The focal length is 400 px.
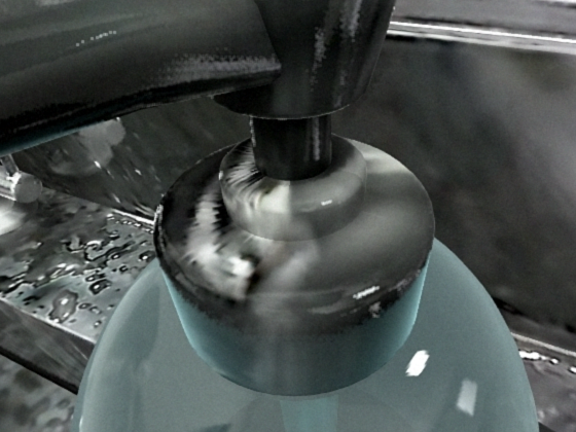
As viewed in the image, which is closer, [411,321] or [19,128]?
[19,128]

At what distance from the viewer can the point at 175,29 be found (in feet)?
0.066

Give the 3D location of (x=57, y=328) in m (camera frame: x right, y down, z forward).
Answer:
(-0.128, 0.063, 0.242)

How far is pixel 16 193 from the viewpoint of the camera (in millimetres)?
270

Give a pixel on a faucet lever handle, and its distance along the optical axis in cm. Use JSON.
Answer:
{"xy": [4, 181], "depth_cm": 27.1}

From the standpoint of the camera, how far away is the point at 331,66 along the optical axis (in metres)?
0.025

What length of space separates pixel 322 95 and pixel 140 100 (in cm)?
1.2

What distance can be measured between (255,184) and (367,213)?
0.011m

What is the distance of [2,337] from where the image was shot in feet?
1.072

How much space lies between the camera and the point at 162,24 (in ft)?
0.065

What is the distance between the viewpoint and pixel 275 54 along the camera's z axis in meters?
0.024

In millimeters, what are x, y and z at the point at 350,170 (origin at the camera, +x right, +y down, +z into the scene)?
(6, -4, 36)

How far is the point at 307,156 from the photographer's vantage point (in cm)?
3.4

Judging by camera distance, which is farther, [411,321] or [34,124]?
[411,321]

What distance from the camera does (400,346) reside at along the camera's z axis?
0.040 metres

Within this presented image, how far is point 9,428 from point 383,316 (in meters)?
0.373
